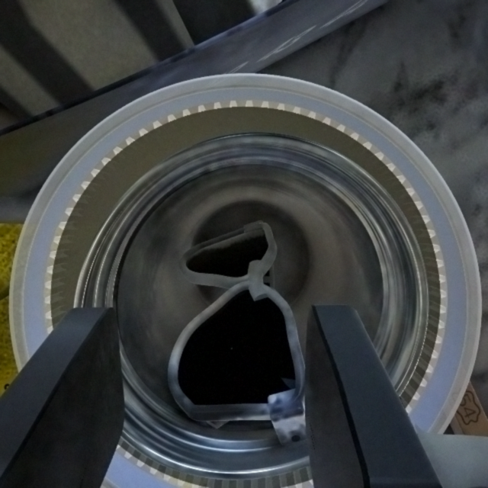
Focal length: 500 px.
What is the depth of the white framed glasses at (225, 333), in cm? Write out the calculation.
Real size ~ 4.2 cm
Endpoints: (179, 335), (297, 332)
Apparent size = sqrt((297 - 179)**2 + (335 - 332)**2) = 118 px
Depth = focal length * real size / apparent size = 500 * 4.2 / 118 = 17.8 cm
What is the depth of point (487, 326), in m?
0.277
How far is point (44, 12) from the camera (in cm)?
23.0
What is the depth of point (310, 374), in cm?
7.1
